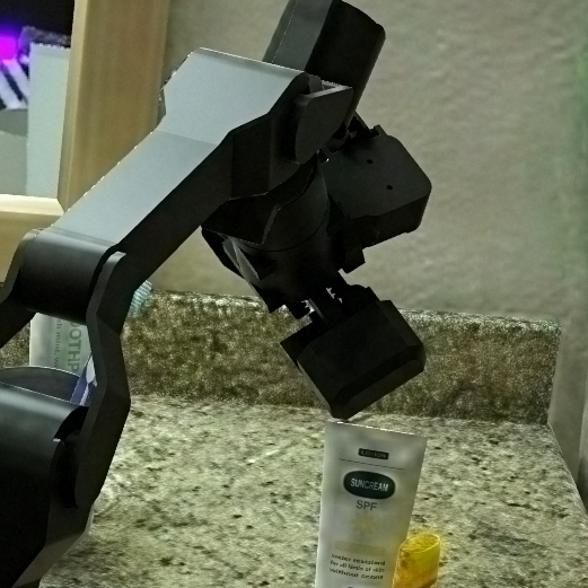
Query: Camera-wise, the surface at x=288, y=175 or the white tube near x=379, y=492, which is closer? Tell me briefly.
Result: The surface at x=288, y=175.
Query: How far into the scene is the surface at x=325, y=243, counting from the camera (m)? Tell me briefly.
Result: I'd say 1.66 m.
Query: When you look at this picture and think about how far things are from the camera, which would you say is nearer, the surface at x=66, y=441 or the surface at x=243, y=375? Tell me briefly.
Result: the surface at x=66, y=441
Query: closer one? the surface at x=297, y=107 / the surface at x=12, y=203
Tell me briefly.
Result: Looks like the surface at x=297, y=107.
